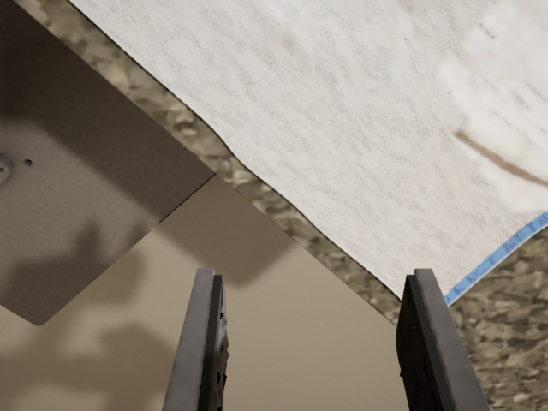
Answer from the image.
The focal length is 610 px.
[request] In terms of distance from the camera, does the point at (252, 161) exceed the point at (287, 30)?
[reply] Yes.
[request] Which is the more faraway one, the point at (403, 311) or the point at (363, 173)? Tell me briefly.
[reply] The farther one is the point at (363, 173).
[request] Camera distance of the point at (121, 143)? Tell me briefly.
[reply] 0.759 m or so.
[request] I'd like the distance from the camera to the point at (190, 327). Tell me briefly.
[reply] The point at (190, 327) sits about 0.127 m away.
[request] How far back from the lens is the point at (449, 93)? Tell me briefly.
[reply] Close to 0.224 m.
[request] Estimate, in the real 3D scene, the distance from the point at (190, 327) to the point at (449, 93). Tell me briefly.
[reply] ~0.143 m
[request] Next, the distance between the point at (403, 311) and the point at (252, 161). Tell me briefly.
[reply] 0.114 m or so.
